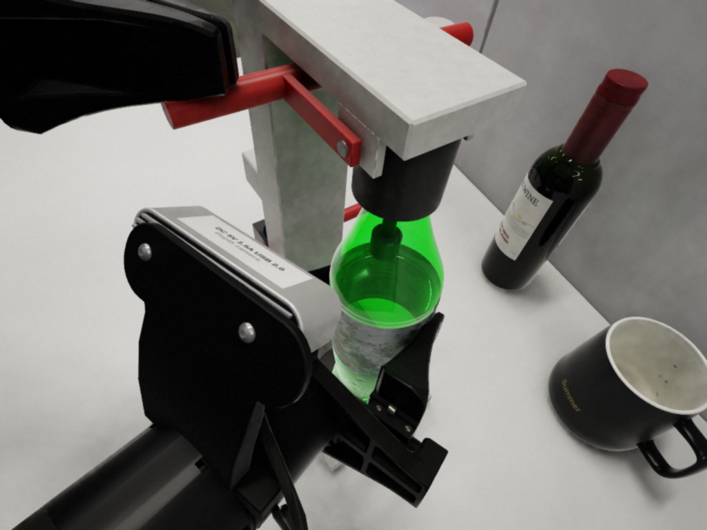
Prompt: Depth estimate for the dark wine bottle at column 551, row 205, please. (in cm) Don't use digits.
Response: Thirty-six centimetres.

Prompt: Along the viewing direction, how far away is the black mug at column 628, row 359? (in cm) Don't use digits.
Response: Thirty-nine centimetres.

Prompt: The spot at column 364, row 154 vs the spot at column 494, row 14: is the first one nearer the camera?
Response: Yep.

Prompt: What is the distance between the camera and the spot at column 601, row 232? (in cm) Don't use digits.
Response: Forty-two centimetres.

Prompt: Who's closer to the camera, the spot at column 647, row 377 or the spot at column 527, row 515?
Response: The spot at column 527, row 515.

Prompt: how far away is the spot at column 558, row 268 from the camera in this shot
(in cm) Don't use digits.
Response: Forty-nine centimetres.

